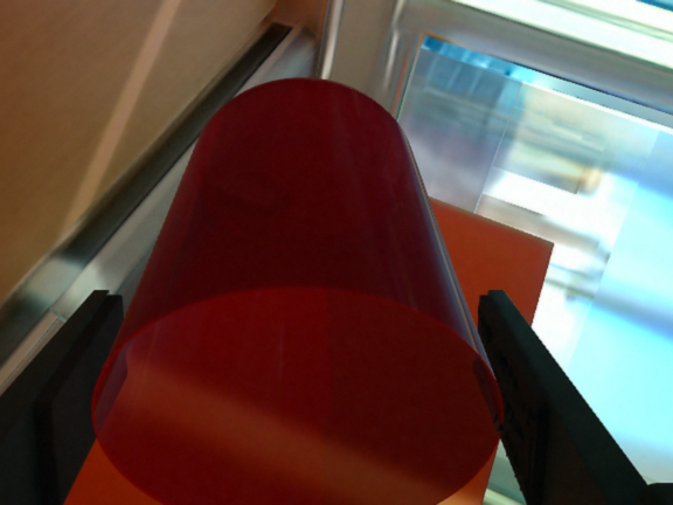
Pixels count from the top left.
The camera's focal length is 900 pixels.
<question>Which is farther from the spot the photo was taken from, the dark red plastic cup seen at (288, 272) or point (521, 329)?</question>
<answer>Point (521, 329).</answer>
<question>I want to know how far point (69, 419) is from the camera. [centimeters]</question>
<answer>Roughly 15.2cm.</answer>
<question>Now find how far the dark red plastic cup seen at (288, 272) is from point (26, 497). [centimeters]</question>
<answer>Roughly 5.4cm.</answer>
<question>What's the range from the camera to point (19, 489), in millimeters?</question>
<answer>Roughly 136mm.</answer>
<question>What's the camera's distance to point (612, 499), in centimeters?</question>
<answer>Roughly 11.5cm.</answer>
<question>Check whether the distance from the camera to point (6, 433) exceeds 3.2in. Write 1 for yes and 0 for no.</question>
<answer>1</answer>
